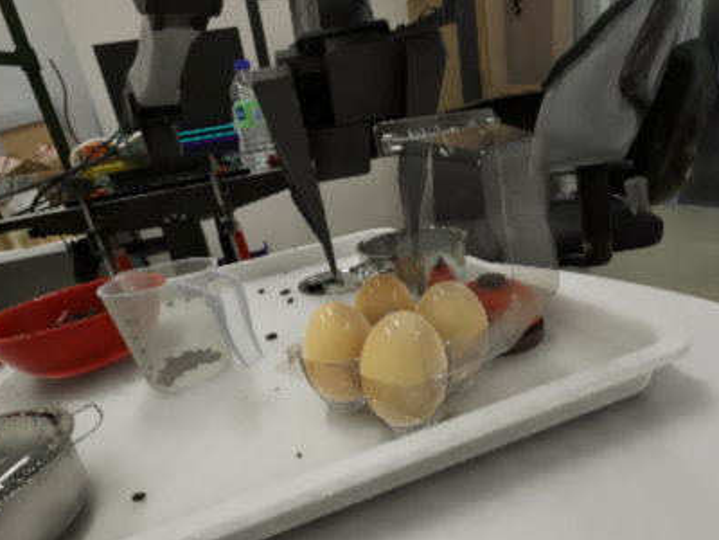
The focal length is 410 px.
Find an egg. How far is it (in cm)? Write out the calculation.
Location: (337, 330)
Edge pixels: (337, 302), (337, 361)
Size in pixels = 361 - 302 = 59 px
True size ≈ 3.3 cm
Depth = focal length × true size / size in pixels = 410 × 3.3 / 59 = 22.9 cm
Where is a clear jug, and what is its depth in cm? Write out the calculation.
Location: (180, 317)
Edge pixels: (125, 343), (246, 296)
Size in pixels = √((246 - 125)² + (343 - 296)²) = 130 px
True size ≈ 9.3 cm
Depth = focal length × true size / size in pixels = 410 × 9.3 / 130 = 29.3 cm
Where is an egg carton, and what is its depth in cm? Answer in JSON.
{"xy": [464, 195], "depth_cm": 14.0}
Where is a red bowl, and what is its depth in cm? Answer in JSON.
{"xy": [67, 346], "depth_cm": 32.4}
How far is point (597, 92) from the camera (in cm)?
112.5
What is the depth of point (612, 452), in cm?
19.2
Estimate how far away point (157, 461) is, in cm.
23.3
